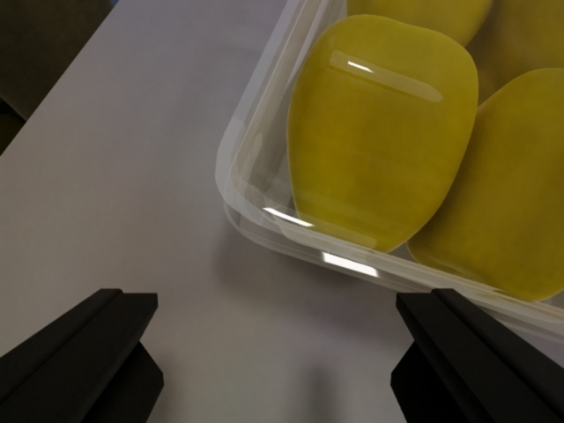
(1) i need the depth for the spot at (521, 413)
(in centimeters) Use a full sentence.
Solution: The depth of the spot at (521, 413) is 4.0 centimeters.
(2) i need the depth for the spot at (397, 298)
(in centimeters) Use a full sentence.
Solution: The depth of the spot at (397, 298) is 7.1 centimeters.
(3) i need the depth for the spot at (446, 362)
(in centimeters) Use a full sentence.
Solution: The depth of the spot at (446, 362) is 5.0 centimeters.
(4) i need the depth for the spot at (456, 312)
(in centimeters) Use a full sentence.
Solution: The depth of the spot at (456, 312) is 6.3 centimeters.
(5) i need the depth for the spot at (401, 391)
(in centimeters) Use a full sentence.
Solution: The depth of the spot at (401, 391) is 6.9 centimeters.
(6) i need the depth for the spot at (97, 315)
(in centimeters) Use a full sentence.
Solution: The depth of the spot at (97, 315) is 6.2 centimeters.
